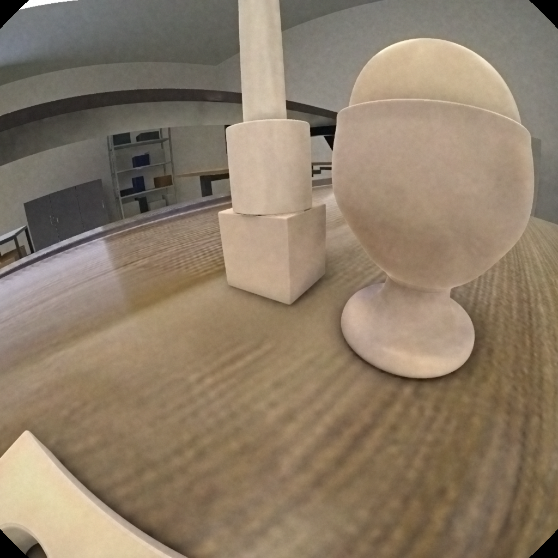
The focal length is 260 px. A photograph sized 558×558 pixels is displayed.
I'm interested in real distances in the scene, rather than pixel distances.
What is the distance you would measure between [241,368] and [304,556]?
0.150 ft

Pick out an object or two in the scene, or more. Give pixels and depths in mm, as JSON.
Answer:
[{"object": "egg cup", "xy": [416, 200], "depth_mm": 35}, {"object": "small cylinder", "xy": [255, 150], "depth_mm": 69}, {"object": "cube block", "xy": [282, 250], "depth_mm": 79}]

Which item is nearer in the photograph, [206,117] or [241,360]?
[241,360]

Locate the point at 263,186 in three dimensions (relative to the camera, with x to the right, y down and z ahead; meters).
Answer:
(-0.005, -0.028, 0.074)

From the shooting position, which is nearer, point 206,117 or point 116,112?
point 116,112

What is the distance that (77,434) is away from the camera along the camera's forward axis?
0.128 ft

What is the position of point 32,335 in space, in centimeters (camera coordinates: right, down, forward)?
(-10.2, 2.4, 7.0)

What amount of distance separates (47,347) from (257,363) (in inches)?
3.13

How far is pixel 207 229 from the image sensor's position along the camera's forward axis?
187 millimetres

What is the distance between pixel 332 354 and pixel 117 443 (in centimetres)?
5.6

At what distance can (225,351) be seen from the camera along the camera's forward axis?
0.223 feet

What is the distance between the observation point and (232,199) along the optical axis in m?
0.084

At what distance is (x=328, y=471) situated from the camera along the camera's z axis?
0.120 ft

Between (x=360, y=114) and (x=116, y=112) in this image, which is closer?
(x=360, y=114)

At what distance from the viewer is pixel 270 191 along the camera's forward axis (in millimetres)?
75

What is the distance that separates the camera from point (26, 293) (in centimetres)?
10.5

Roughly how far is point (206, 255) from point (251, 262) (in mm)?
55

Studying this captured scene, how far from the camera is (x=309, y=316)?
8.1 centimetres
